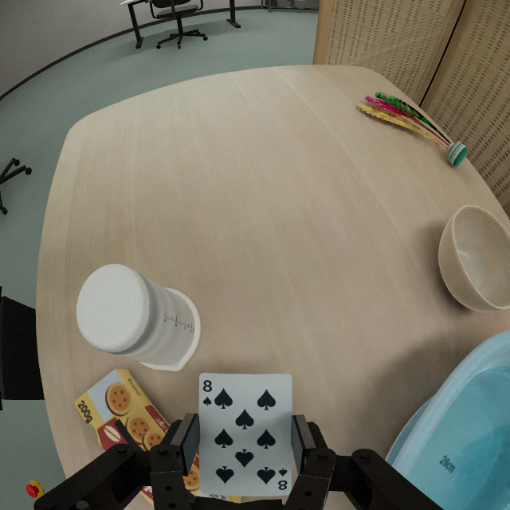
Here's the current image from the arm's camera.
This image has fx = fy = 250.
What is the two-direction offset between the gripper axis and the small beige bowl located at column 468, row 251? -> right 26 cm, up 12 cm
